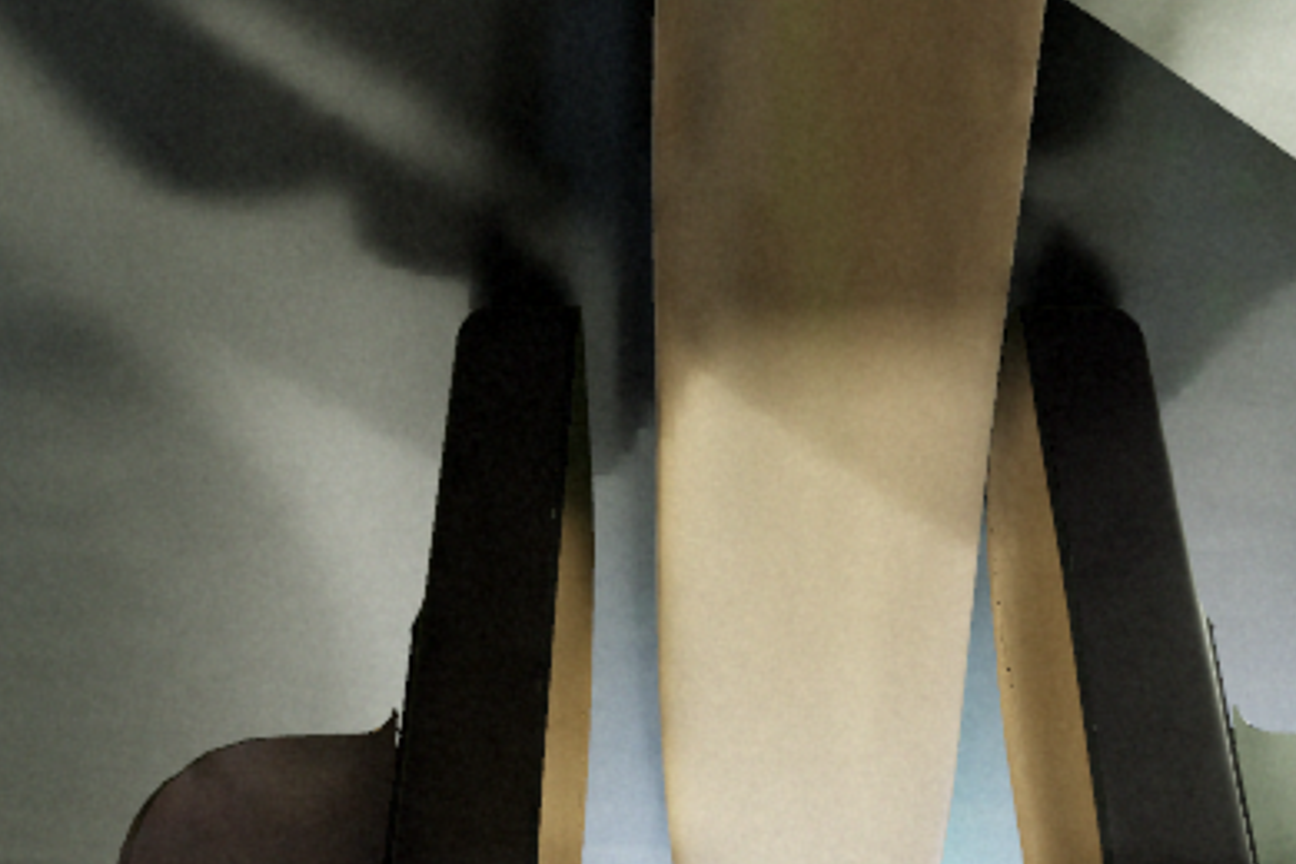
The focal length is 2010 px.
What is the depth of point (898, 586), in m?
0.129
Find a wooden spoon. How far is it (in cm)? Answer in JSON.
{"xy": [855, 446], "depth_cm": 11.6}
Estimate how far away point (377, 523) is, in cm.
13.1
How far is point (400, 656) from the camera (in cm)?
14.5
